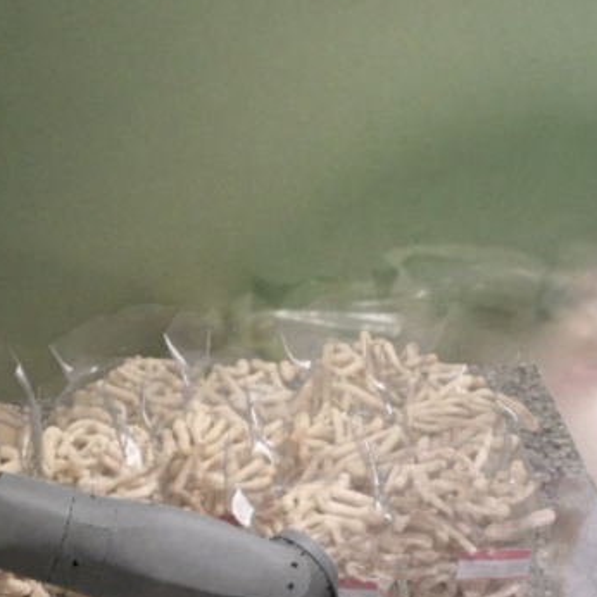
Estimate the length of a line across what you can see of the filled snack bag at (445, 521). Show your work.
Actual span ≈ 17.2 cm
Edges: (393, 537), (525, 498)
Apparent span = √((525 − 393)² + (537 − 498)²) = 138 px
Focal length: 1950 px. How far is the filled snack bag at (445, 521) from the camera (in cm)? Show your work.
Distance = focal length × actual span ÷ apparent span = 1950 × 17.2 ÷ 138 = 243.0 cm
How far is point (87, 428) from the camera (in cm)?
242.9
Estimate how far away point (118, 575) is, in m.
1.616
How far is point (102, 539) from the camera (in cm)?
161.9
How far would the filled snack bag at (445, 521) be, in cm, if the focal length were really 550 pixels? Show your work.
Distance = focal length × actual span ÷ apparent span = 550 × 17.2 ÷ 138 = 68.6 cm
